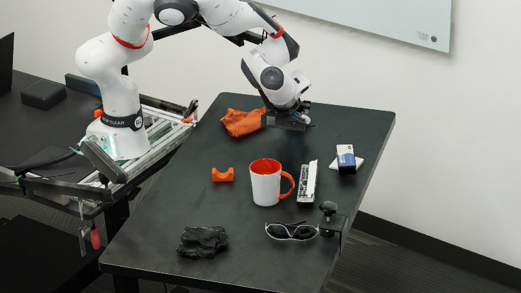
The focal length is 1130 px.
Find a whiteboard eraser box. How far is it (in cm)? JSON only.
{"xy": [348, 151], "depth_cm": 334.1}
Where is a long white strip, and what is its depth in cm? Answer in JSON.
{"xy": [311, 181], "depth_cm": 322.5}
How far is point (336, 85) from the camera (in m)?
4.236
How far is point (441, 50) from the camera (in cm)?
382.0
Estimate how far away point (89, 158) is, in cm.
279.3
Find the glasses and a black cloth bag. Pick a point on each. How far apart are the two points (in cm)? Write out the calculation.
Glasses: pixel (311, 230), depth ≈ 301.4 cm
Black cloth bag: pixel (199, 246), depth ≈ 297.9 cm
Offset across the image ≈ 30.0 cm
Depth offset = 301.4 − 297.9 = 3.5 cm
Total distance = √(offset across the image² + depth offset²) = √(30.0² + 3.5²) = 30.2 cm
